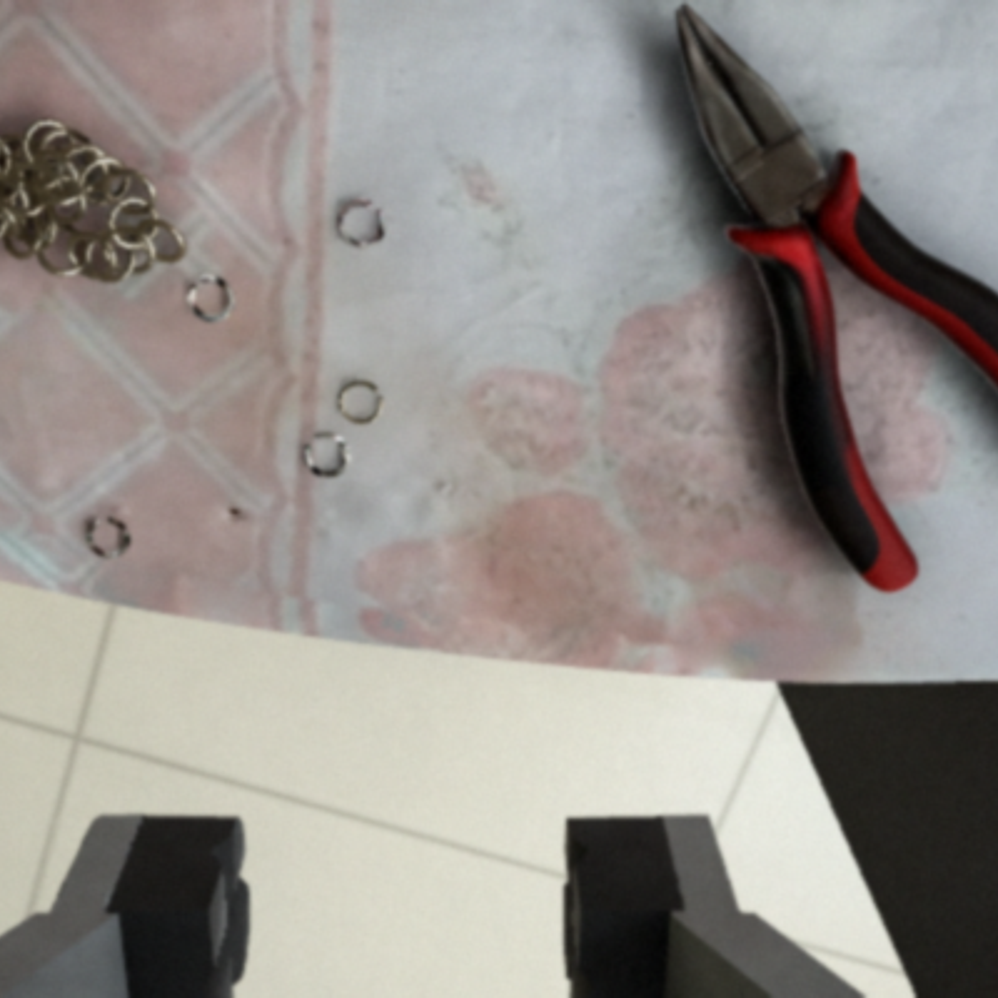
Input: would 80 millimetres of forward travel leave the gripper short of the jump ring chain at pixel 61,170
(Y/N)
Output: Y
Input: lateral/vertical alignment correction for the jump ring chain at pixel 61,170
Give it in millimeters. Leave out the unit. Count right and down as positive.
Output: [-66, -58]
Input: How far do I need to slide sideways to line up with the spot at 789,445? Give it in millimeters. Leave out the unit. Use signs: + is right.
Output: +68
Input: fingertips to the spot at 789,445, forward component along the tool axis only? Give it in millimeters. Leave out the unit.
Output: 116
